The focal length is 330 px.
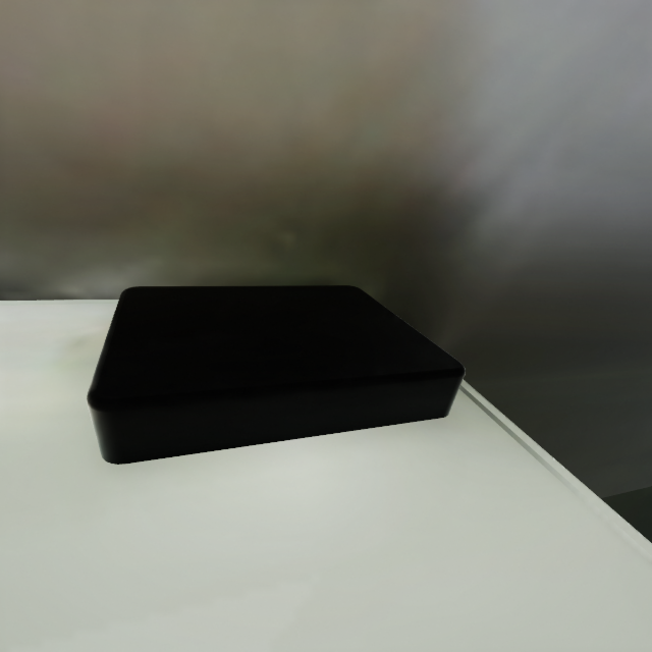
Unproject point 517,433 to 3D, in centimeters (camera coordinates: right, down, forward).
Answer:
(10.0, 5.6, 17.4)

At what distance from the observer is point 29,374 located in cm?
16.8

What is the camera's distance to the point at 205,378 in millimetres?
135

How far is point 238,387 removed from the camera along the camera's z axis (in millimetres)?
132

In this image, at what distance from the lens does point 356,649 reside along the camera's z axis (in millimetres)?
91

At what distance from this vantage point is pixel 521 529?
0.129m

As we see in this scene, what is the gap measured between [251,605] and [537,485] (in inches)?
5.05

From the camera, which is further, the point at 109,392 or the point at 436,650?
the point at 109,392

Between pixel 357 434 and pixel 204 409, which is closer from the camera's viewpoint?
pixel 204 409

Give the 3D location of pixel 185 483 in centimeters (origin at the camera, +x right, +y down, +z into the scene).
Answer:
(-5.4, 6.1, 12.8)

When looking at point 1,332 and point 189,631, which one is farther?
point 1,332

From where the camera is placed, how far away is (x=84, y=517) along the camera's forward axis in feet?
0.369

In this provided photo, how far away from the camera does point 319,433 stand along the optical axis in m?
0.155

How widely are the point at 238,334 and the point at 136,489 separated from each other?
3.02 inches

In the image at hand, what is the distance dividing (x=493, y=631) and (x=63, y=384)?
0.203 metres

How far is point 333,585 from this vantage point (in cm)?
10.4

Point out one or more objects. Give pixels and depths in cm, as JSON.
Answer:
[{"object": "black slab", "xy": [166, 367], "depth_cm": 13.8}]

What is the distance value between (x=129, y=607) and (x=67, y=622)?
0.015 metres
